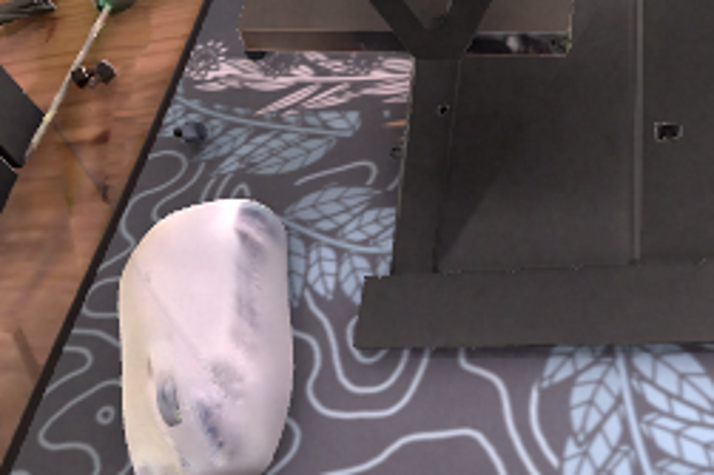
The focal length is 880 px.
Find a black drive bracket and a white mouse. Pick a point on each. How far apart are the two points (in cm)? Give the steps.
Black drive bracket: pixel (507, 234), depth ≈ 31.3 cm
White mouse: pixel (237, 345), depth ≈ 29.1 cm
Difference in the image plane ≈ 9.9 cm
Depth difference = 31.3 − 29.1 = 2.2 cm
Distance = √(difference in the image plane² + depth difference²) = √(9.9² + 2.2²) = 10.1 cm
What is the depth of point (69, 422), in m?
0.335
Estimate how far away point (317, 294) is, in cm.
33.3
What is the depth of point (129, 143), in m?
0.423
